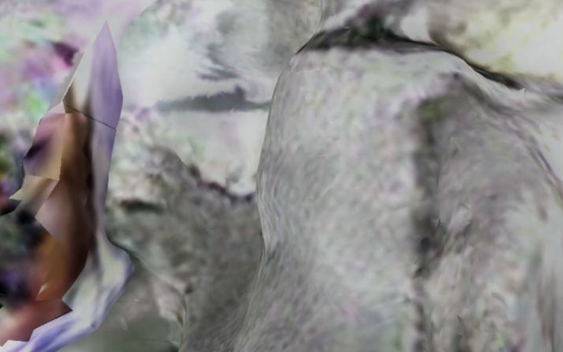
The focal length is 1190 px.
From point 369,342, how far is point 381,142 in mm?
29

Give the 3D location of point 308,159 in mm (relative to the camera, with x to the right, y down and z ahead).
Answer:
(4, -2, 181)

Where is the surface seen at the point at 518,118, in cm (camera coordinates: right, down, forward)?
(3.5, -0.9, 17.9)

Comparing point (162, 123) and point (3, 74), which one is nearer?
point (3, 74)

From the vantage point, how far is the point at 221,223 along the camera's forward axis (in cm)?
21.9

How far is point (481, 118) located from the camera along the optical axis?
0.17 meters

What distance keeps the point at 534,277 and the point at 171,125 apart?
0.266ft

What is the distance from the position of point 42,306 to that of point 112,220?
0.02m

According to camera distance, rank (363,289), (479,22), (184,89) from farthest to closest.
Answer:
1. (184,89)
2. (479,22)
3. (363,289)

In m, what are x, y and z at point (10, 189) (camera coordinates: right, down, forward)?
(-0.044, 0.002, 0.191)

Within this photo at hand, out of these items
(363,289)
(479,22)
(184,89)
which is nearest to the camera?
(363,289)

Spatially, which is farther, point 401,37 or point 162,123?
point 162,123

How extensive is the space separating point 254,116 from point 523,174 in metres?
0.07

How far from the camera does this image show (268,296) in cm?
18.8

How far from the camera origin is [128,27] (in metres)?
0.20

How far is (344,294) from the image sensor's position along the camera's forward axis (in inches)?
6.85

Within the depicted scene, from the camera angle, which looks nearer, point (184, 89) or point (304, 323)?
point (304, 323)

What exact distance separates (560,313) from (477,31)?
0.05 meters

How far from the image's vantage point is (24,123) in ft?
0.63

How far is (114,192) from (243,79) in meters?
0.04

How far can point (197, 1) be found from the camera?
0.20 meters

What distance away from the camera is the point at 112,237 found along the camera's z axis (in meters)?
0.21

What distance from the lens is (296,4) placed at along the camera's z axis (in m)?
0.21
